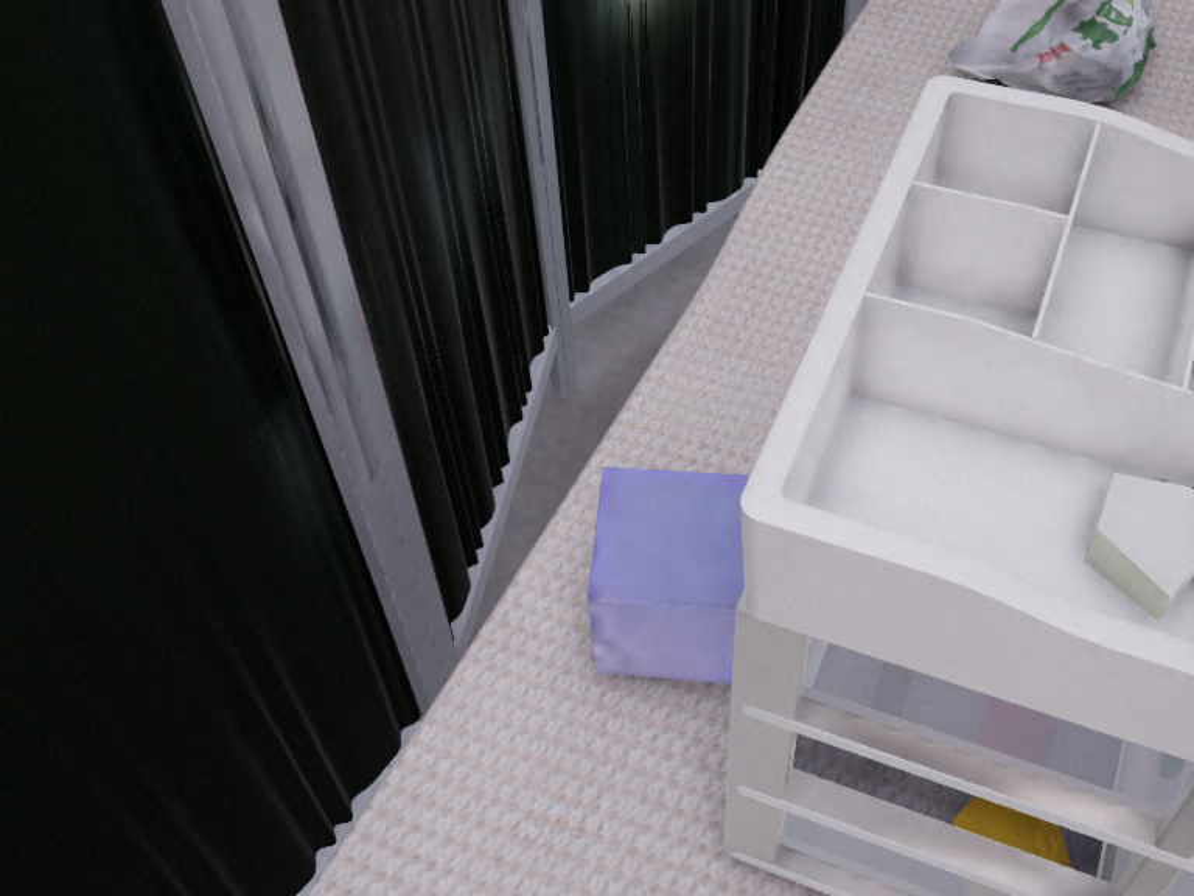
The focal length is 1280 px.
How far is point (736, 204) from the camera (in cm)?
174.2
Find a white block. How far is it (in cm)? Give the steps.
Position in the image: (1132, 511)
Endpoints: (1129, 598), (1164, 482)
Size in pixels = sqrt((1164 - 1129)**2 + (598 - 482)**2) = 121 px
Real size ~ 3.7 cm
Depth = focal length * real size / size in pixels = 1280 * 3.7 / 121 = 39.1 cm
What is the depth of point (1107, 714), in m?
0.345
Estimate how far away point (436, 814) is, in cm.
54.8
